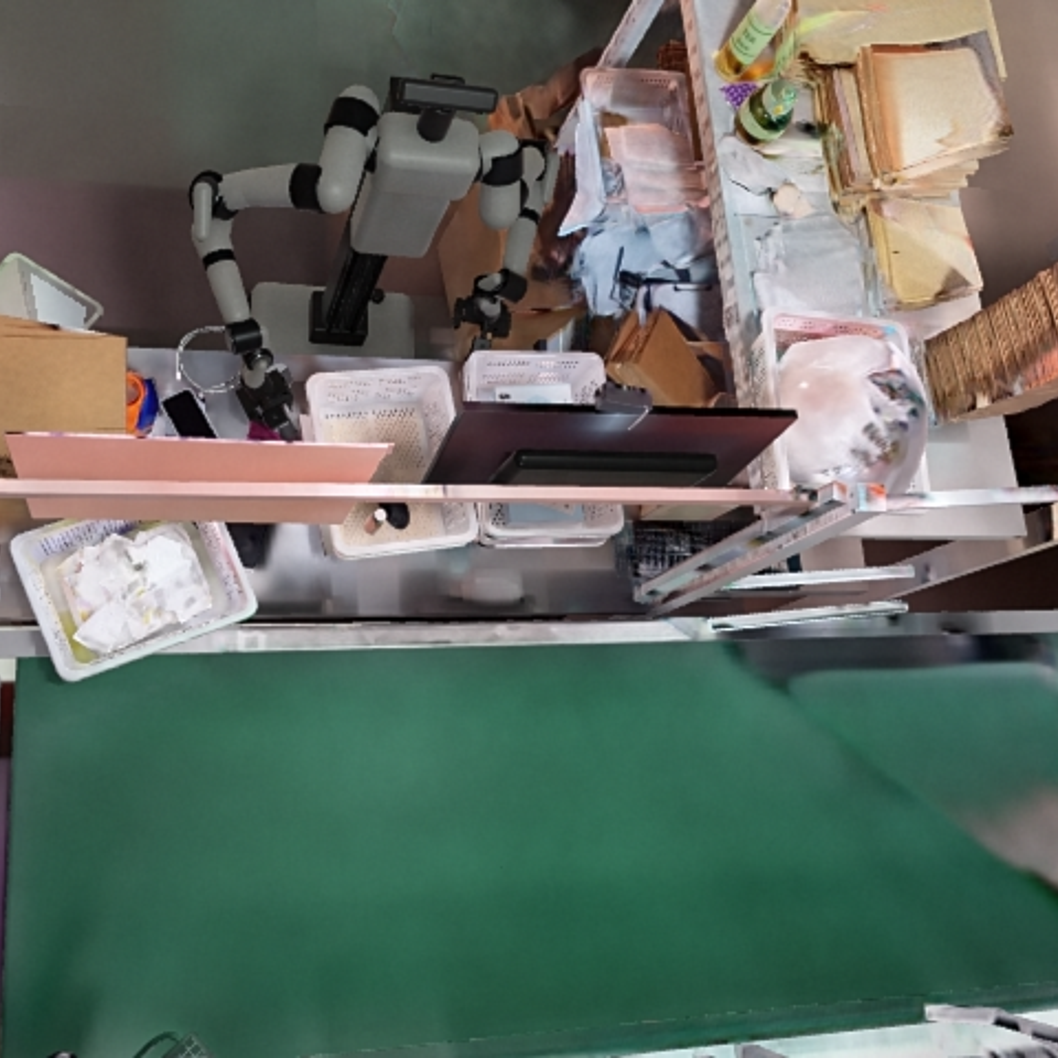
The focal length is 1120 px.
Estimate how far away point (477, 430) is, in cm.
162.7
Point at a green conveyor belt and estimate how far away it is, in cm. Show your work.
Position in the image: (373, 774)
Edges: (616, 644), (625, 1022)
Apparent size = √((625 - 616)² + (1022 - 644)²) = 378 px
Actual size ≈ 78.4 cm
Distance = focal length × actual size / apparent size = 1120 × 78.4 / 378 = 232.3 cm
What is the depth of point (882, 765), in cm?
257.3
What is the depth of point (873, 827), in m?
2.527
